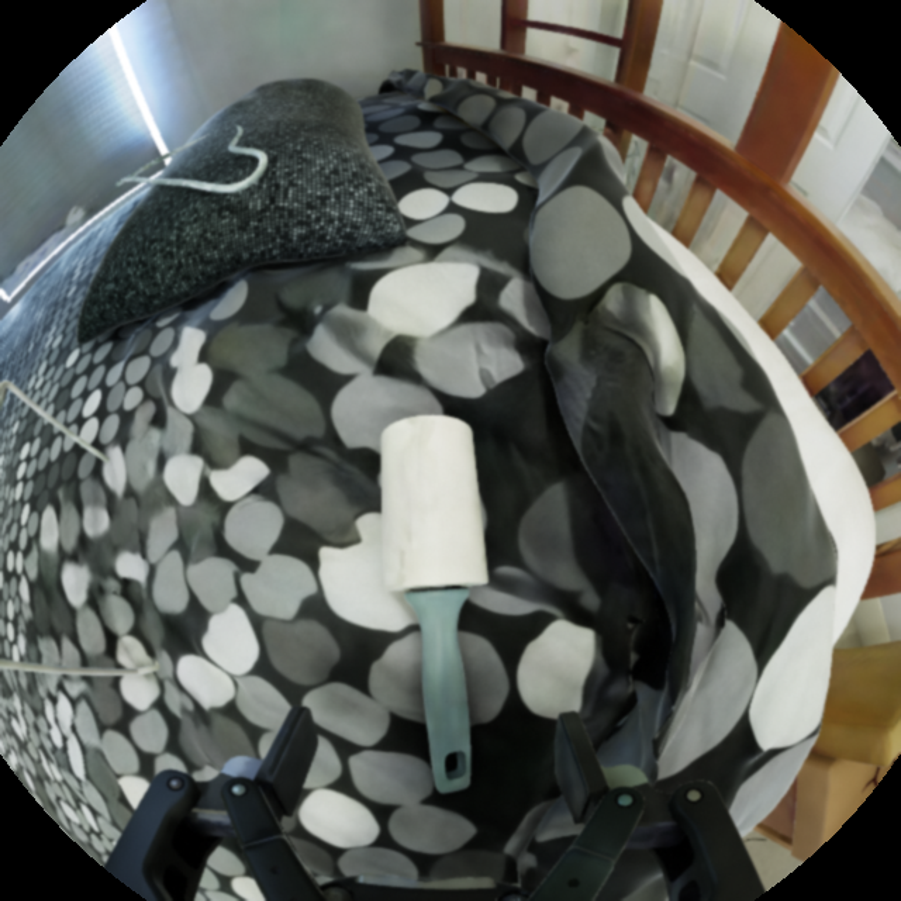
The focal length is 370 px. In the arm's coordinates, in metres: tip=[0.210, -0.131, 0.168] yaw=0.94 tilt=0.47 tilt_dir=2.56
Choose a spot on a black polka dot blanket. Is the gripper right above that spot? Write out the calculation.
Black polka dot blanket: pixel (615, 342)
Going straight down, the gripper lands at: (443, 673)
Error right in the picture ≈ 0.110 m
Error up in the picture ≈ 0.192 m
Picture right, in the arm's axes = (cos(yaw), sin(yaw)) = (cos(0.94), sin(0.94)) = (0.590, 0.808)
Picture up, in the arm's axes = (-sin(yaw), cos(yaw)) = (-0.808, 0.590)
Move = error right * picture right + error up * picture up = 0.110 * (0.590, 0.808) + 0.192 * (-0.808, 0.590) = (-0.090, 0.202) m
Target = tip + move = (0.210, -0.131) + (-0.090, 0.202) = (0.120, 0.071) m
Length of the move = sqrt((-0.090)^2 + 0.202^2) = 0.221 m
Lined up (within 0.02 m)? 0.221 >= 0.02, so no
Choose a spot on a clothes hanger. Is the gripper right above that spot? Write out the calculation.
Clothes hanger: pixel (237, 186)
Going straight down, the gripper lands at: (443, 673)
Error right in the picture ≈ -0.175 m
Error up in the picture ≈ 0.340 m
Picture right, in the arm's axes = (cos(yaw), sin(yaw)) = (cos(0.94), sin(0.94)) = (0.590, 0.808)
Picture up, in the arm's axes = (-sin(yaw), cos(yaw)) = (-0.808, 0.590)
Move = error right * picture right + error up * picture up = -0.175 * (0.590, 0.808) + 0.340 * (-0.808, 0.590) = (-0.378, 0.059) m
Target = tip + move = (0.210, -0.131) + (-0.378, 0.059) = (-0.168, -0.072) m
Length of the move = sqrt((-0.378)^2 + 0.059^2) = 0.383 m
Lined up (within 0.02 m)? 0.383 >= 0.02, so no
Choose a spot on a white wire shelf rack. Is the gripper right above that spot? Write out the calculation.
White wire shelf rack: pixel (103, 672)
Going straight down, the gripper lands at: (443, 673)
Error right in the picture ≈ -0.259 m
Error up in the picture ≈ -0.049 m
Picture right, in the arm's axes = (cos(yaw), sin(yaw)) = (cos(0.94), sin(0.94)) = (0.590, 0.808)
Picture up, in the arm's axes = (-sin(yaw), cos(yaw)) = (-0.808, 0.590)
Move = error right * picture right + error up * picture up = -0.259 * (0.590, 0.808) + (-0.049) * (-0.808, 0.590) = (-0.113, -0.238) m
Target = tip + move = (0.210, -0.131) + (-0.113, -0.238) = (0.097, -0.369) m
Length of the move = sqrt((-0.113)^2 + (-0.238)^2) = 0.263 m
Lined up (within 0.02 m)? 0.263 >= 0.02, so no
